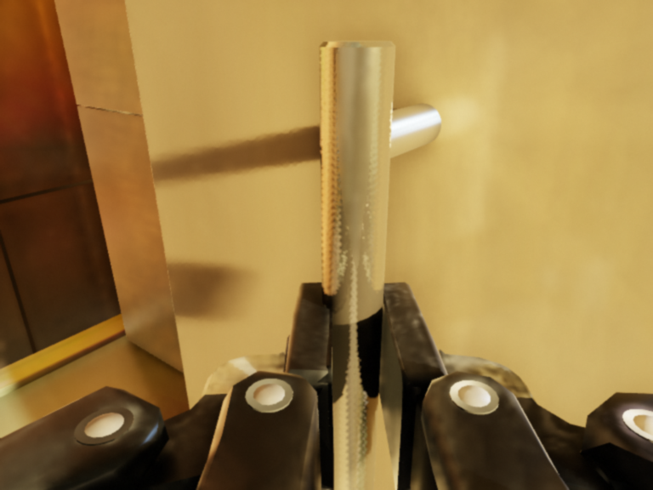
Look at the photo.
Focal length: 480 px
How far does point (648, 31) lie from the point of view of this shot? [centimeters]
7.1

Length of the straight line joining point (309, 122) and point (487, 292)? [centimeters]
5.6

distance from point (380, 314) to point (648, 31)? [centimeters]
6.1

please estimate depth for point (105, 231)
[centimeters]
78.6

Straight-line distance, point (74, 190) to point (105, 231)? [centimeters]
10.7

